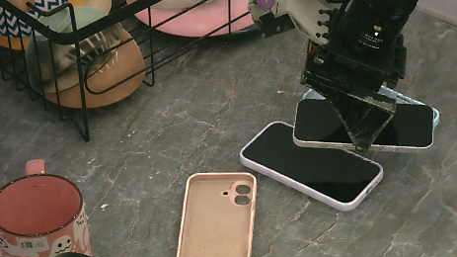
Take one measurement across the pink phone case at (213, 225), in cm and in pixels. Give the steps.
Actual span: about 7.7 cm
Edge pixels: (180, 222), (253, 229)
Span in the image = sqrt((253 - 180)^2 + (229 - 222)^2) = 73 px
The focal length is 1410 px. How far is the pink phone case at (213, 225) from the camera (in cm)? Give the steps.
Distance from the camera = focal length * actual span / span in the image = 1410 * 7.7 / 73 = 148.7 cm
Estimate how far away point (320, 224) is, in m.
1.487
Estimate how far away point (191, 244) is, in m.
1.461
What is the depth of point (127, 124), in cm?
161.2
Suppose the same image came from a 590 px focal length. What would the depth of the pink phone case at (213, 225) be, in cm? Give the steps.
Distance from the camera = focal length * actual span / span in the image = 590 * 7.7 / 73 = 62.2 cm
